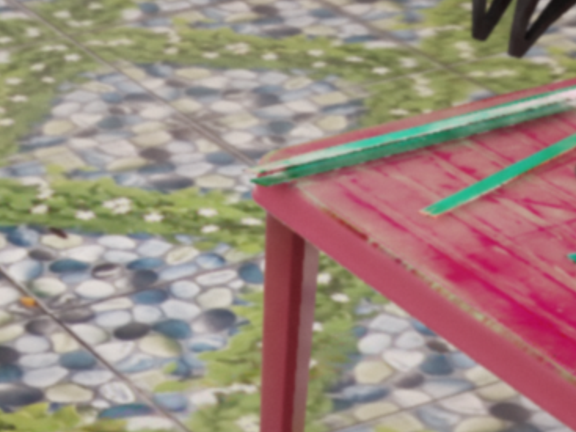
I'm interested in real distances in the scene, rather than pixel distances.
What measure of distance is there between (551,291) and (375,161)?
0.24m

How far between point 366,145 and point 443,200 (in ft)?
0.32

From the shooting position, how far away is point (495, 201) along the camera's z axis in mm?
1616

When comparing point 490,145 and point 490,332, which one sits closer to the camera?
point 490,332

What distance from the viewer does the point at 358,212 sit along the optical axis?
160.1 centimetres

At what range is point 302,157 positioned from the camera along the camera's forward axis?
1666 millimetres

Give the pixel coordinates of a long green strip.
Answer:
(468, 195)

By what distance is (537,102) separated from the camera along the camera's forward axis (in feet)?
5.76

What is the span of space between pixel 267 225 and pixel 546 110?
0.24 metres

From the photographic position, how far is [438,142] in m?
1.71

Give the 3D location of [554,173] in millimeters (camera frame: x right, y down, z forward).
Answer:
(193, -31, 1660)

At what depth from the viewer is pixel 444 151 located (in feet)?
5.57

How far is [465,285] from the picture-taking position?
4.912 feet

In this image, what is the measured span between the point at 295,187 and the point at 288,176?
0.043ft

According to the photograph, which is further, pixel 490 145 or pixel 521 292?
pixel 490 145

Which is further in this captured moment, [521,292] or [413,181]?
[413,181]

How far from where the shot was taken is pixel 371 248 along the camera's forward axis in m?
1.56

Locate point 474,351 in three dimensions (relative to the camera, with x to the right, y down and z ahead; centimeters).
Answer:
(11.9, 8.6, 146.4)
